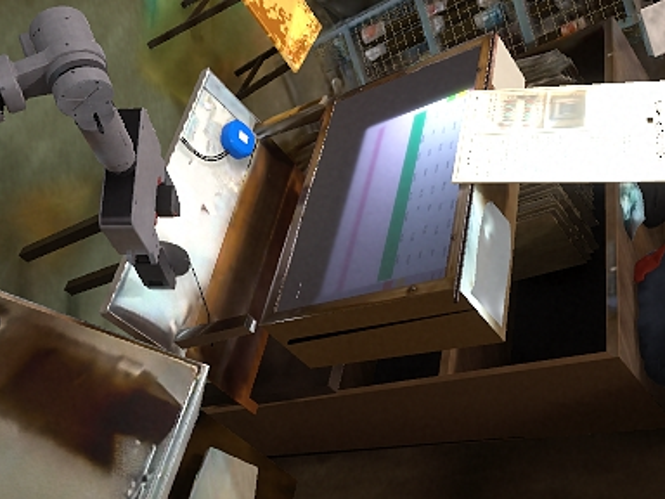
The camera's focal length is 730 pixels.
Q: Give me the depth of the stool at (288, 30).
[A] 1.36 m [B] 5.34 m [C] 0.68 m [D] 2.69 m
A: D
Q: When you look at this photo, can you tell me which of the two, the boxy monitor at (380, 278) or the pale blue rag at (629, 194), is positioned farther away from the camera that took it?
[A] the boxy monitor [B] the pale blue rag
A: B
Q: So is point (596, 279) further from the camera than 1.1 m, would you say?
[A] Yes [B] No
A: A
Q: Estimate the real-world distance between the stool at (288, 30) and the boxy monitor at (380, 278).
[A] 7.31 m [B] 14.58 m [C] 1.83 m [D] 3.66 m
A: C
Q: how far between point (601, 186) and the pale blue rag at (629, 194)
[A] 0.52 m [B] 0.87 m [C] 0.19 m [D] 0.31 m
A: A
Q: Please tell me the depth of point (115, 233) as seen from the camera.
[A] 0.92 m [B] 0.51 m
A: A
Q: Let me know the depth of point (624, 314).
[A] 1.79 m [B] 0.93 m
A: A
